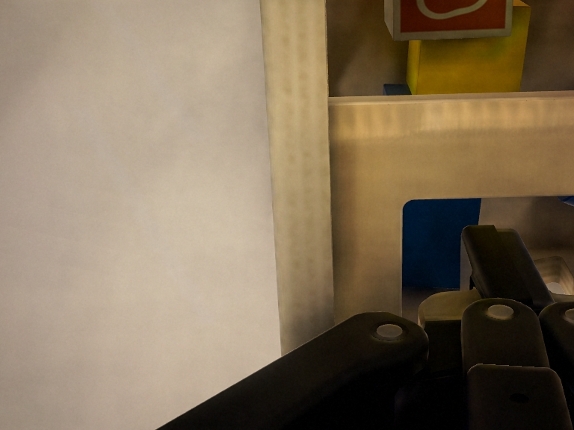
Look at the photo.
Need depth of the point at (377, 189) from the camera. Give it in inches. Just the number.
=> 5.7
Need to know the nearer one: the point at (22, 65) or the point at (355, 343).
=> point at (355, 343)
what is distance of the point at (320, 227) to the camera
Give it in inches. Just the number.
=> 5.3
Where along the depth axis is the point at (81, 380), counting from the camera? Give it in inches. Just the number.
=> 12.6
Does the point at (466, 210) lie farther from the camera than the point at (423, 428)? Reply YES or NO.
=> YES
